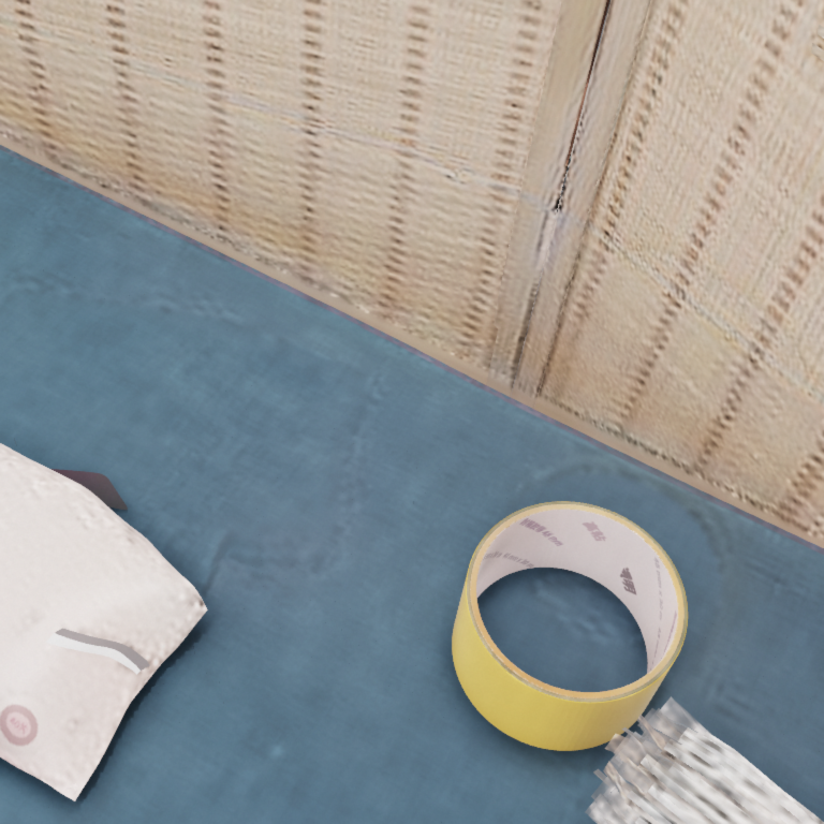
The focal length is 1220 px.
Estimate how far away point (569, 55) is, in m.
0.720
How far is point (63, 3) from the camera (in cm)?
78.7
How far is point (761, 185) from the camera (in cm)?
65.4
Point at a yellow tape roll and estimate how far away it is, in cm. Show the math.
Pixel: (589, 541)
Opposite edges: (500, 730), (627, 518)
Size in pixels = sqrt((627 - 500)**2 + (730 - 518)**2) = 247 px
True size ~ 9.9 cm
Depth = focal length * true size / size in pixels = 1220 * 9.9 / 247 = 48.9 cm
